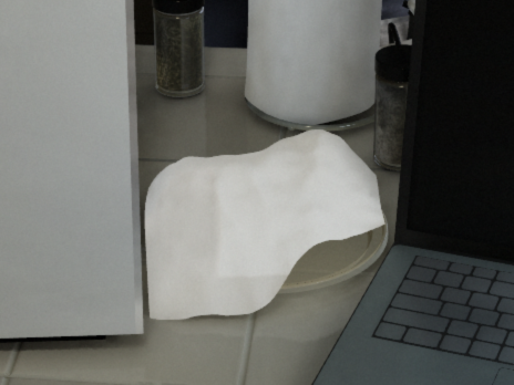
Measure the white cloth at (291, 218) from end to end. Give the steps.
Actual span ≈ 17.1 cm
Edge pixels: (146, 250), (379, 200)
Span in the image = √((379 − 146)² + (250 − 200)²) = 238 px
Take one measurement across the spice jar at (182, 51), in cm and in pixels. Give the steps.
Actual span ≈ 4.2 cm
Edge pixels: (154, 52), (204, 51)
Span in the image = √((204 − 154)² + (52 − 51)²) = 50 px
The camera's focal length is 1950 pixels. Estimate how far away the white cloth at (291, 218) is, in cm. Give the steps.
Depth = focal length × actual span / span in the image = 1950 × 17.1 / 238 = 140.1 cm
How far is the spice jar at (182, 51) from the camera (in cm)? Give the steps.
Depth = focal length × actual span / span in the image = 1950 × 4.2 / 50 = 163.8 cm
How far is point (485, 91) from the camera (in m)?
1.319
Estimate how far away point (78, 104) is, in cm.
121.4
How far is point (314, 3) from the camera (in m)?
1.517
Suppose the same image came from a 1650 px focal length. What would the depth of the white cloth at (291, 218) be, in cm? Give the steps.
Depth = focal length × actual span / span in the image = 1650 × 17.1 / 238 = 118.6 cm
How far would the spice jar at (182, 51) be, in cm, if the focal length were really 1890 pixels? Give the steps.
Depth = focal length × actual span / span in the image = 1890 × 4.2 / 50 = 158.8 cm
